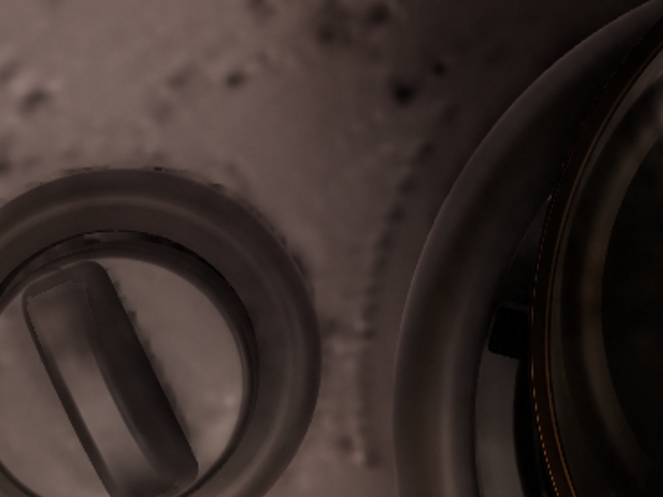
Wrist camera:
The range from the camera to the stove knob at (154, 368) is 17.5 cm.
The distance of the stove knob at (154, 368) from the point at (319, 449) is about 2.8 cm.
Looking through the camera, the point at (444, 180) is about 18.4 cm away.
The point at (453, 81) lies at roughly 18.3 cm from the camera.
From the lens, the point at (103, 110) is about 18.5 cm away.
